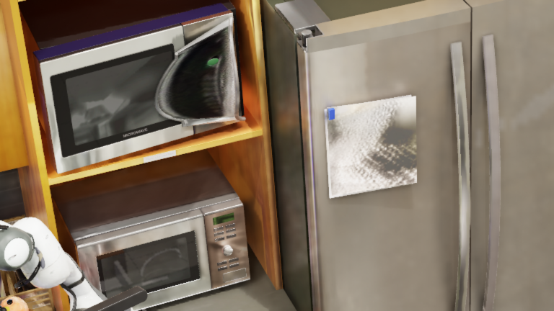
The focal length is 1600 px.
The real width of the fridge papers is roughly 22 centimeters.
